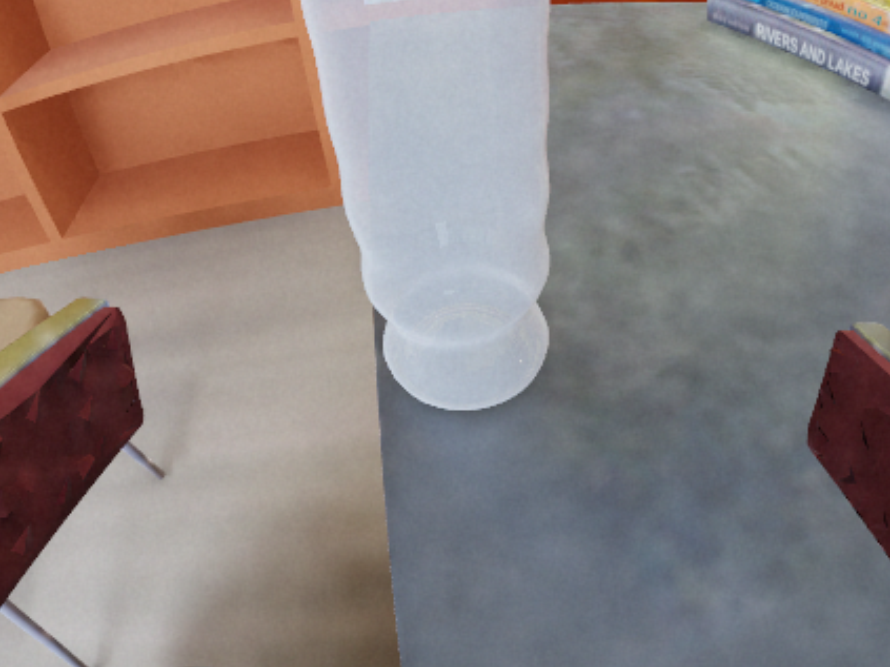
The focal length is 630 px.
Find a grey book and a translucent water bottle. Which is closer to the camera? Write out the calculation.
Grey book: pixel (872, 64), depth ≈ 37.7 cm
Translucent water bottle: pixel (440, 43), depth ≈ 11.9 cm
Depths: 11.9 < 37.7
Closer to the camera: translucent water bottle
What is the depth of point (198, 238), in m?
1.567
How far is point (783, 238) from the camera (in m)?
0.265
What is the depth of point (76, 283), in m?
1.465
